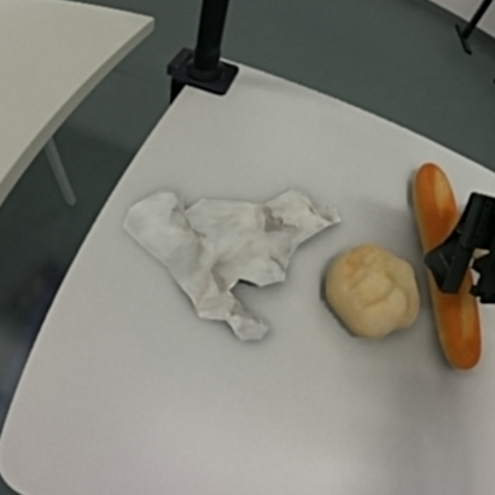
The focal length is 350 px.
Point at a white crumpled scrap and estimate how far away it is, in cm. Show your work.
Pixel: (234, 248)
Edges: (158, 191), (284, 273)
Apparent size = sqrt((284 - 158)**2 + (273 - 191)**2) = 150 px
Real size ~ 15.1 cm
Distance from the camera = focal length * real size / apparent size = 350 * 15.1 / 150 = 35.2 cm
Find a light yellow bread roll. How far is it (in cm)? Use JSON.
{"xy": [368, 309], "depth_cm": 31.5}
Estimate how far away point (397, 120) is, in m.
1.824
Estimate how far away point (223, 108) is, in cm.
45.1
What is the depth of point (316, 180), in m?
0.427
